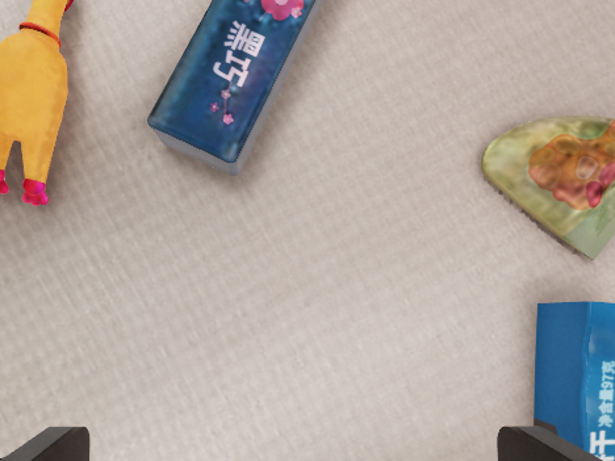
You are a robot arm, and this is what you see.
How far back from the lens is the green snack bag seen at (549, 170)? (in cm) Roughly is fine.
28
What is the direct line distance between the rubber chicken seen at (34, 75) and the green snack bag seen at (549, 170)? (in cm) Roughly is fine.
32
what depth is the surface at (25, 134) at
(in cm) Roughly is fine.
24
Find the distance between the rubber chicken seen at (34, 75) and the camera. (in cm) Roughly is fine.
23
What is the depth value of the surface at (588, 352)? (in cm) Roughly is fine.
25
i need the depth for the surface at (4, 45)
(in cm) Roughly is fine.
23
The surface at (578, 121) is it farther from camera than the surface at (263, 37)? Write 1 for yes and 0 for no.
1
